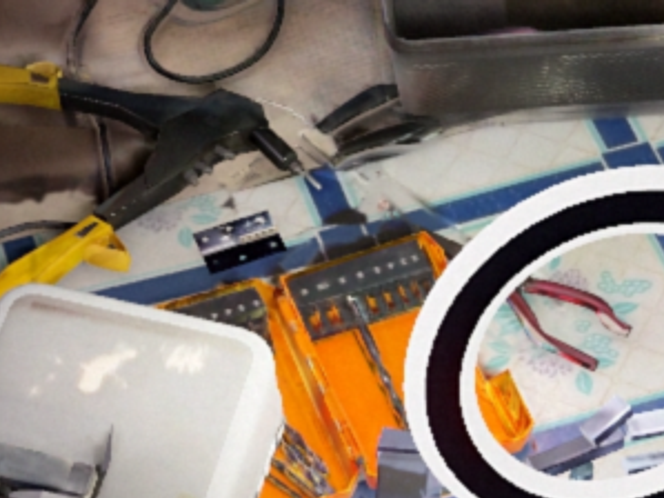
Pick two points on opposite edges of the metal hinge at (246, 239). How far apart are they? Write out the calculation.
Physical span ≈ 6.3 cm
Opposite edges: (202, 254), (277, 229)
Apparent span = sqrt((277 - 202)^2 + (254 - 229)^2) = 79 px
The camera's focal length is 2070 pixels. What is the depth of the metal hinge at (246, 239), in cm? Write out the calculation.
Distance from the camera = focal length * physical span / apparent span = 2070 * 6.3 / 79 = 165.1 cm
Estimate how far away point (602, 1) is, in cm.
175.4
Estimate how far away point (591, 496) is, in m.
1.138
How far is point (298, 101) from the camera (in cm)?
171.6
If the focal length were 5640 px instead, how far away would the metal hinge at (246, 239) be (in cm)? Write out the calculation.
Distance from the camera = focal length * physical span / apparent span = 5640 * 6.3 / 79 = 449.8 cm
